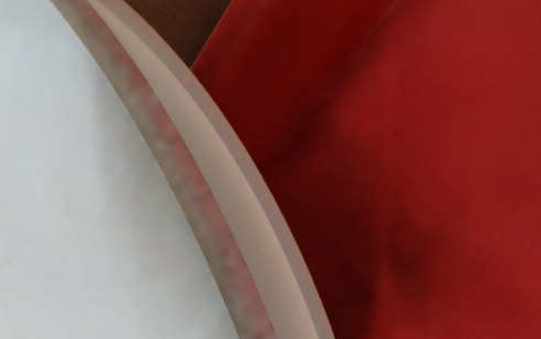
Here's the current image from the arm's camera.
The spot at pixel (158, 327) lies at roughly 111 millimetres from the camera.
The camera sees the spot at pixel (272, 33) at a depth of 98 millimetres.
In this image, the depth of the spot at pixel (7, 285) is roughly 155 millimetres.
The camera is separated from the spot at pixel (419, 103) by 101 millimetres.
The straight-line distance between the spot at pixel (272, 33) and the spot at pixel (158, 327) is 52 millimetres.
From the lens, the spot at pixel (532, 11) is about 86 millimetres away.
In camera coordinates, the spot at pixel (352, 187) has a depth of 113 millimetres.
